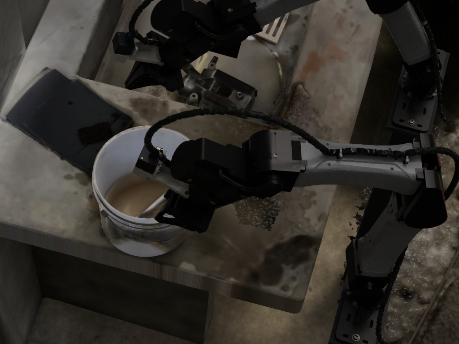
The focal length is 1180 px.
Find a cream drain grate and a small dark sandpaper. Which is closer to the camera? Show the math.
Cream drain grate: pixel (265, 36), depth ≈ 252.8 cm
Small dark sandpaper: pixel (101, 131), depth ≈ 219.8 cm
Compare the depths: 219.8 < 252.8
Closer to the camera: small dark sandpaper
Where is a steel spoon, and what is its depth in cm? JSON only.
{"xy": [154, 204], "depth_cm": 206.5}
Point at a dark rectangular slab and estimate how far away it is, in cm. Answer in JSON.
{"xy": [53, 101], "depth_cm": 222.9}
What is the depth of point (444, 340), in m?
2.930
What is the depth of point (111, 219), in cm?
197.2
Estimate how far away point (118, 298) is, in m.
2.823
